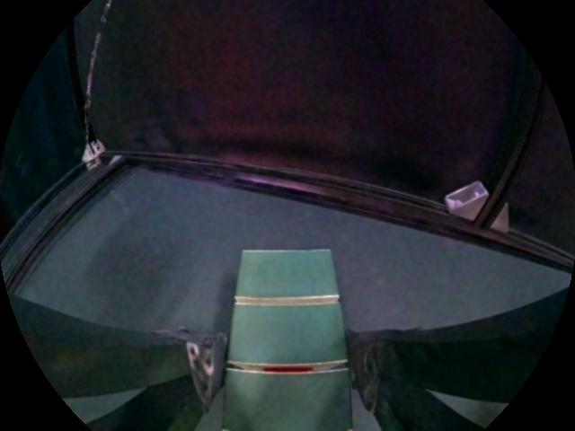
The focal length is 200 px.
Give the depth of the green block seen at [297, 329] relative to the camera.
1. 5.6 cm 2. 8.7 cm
1
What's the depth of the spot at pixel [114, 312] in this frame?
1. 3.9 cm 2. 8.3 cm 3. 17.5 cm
2
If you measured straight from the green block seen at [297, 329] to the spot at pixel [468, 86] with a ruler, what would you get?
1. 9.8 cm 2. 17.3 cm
2
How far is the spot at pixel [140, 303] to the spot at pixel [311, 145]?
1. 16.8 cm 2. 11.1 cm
1
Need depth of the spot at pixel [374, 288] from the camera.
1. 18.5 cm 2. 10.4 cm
2
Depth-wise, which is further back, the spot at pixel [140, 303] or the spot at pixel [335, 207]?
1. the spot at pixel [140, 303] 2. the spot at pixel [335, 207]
2
